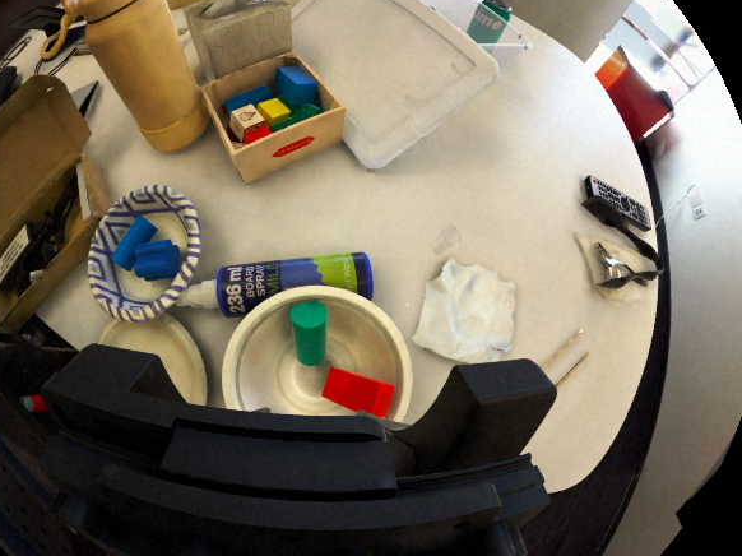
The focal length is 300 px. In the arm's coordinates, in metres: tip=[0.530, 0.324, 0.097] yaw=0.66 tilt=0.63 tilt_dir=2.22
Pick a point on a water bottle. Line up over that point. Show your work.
Water bottle: pixel (117, 38)
Where the gripper would land: (315, 384)
Offset right in the image ~ -0.187 m
Offset up in the image ~ 0.273 m
Image right, in the arm's axes = (cos(yaw), sin(yaw)) = (cos(0.66), sin(0.66)) = (0.790, 0.613)
Image up, in the arm's axes = (-sin(yaw), cos(yaw)) = (-0.613, 0.790)
Move = offset right * image right + offset up * image up = -0.187 * (0.790, 0.613) + 0.273 * (-0.613, 0.790) = (-0.315, 0.101) m
New position = tip + move = (0.530, 0.324) + (-0.315, 0.101) = (0.215, 0.425) m
Length of the move = sqrt((-0.315)**2 + 0.101**2) = 0.331 m
Lined up already (within 0.02 m)? 0.331 >= 0.02, so no
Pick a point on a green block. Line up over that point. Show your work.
Green block: pixel (309, 341)
Where the gripper would land: (315, 384)
Offset right in the image ~ -0.005 m
Offset up in the image ~ 0.041 m
Image right, in the arm's axes = (cos(yaw), sin(yaw)) = (cos(0.66), sin(0.66)) = (0.790, 0.613)
Image up, in the arm's axes = (-sin(yaw), cos(yaw)) = (-0.613, 0.790)
Move = offset right * image right + offset up * image up = -0.005 * (0.790, 0.613) + 0.041 * (-0.613, 0.790) = (-0.029, 0.029) m
New position = tip + move = (0.530, 0.324) + (-0.029, 0.029) = (0.501, 0.353) m
Length of the move = sqrt((-0.029)**2 + 0.029**2) = 0.041 m
Lined up already (within 0.02 m)? 0.041 >= 0.02, so no
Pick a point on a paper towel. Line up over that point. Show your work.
Paper towel: pixel (463, 304)
Where the gripper would land: (315, 384)
Offset right in the image ~ 0.157 m
Offset up in the image ~ 0.080 m
Image right, in the arm's axes = (cos(yaw), sin(yaw)) = (cos(0.66), sin(0.66)) = (0.790, 0.613)
Image up, in the arm's axes = (-sin(yaw), cos(yaw)) = (-0.613, 0.790)
Move = offset right * image right + offset up * image up = 0.157 * (0.790, 0.613) + 0.080 * (-0.613, 0.790) = (0.075, 0.159) m
New position = tip + move = (0.530, 0.324) + (0.075, 0.159) = (0.605, 0.483) m
Length of the move = sqrt(0.075**2 + 0.159**2) = 0.176 m
Lined up already (within 0.02 m)? 0.176 >= 0.02, so no
